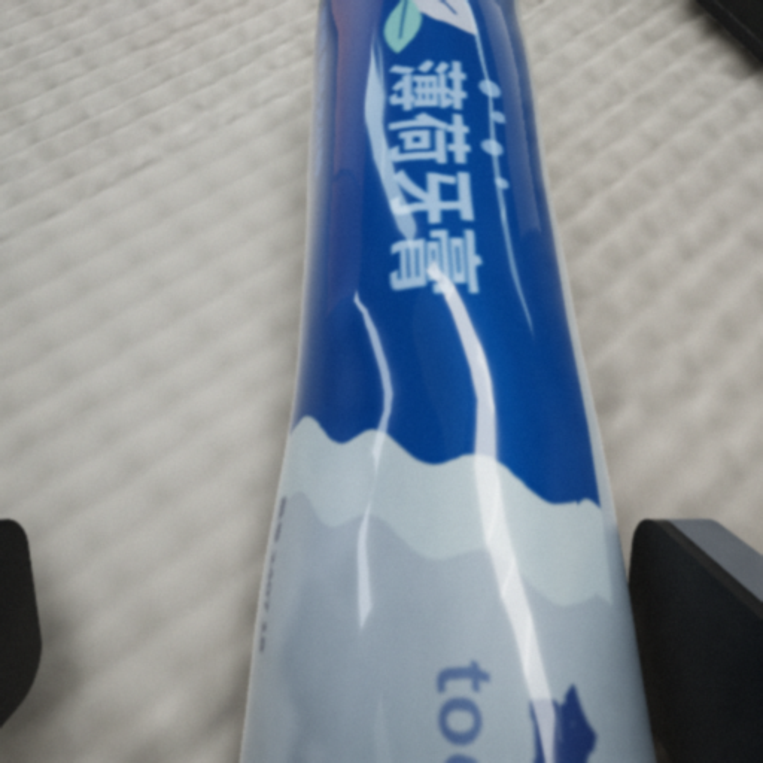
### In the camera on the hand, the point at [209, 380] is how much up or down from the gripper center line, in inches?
0.7 inches up

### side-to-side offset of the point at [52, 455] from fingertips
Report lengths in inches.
2.0 inches left

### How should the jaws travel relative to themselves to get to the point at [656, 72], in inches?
2.9 inches right; 3.3 inches up; 3.6 inches forward

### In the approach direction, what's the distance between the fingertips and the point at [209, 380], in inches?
1.5 inches

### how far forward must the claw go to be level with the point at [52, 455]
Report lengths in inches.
1.2 inches

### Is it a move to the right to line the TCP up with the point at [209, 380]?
no

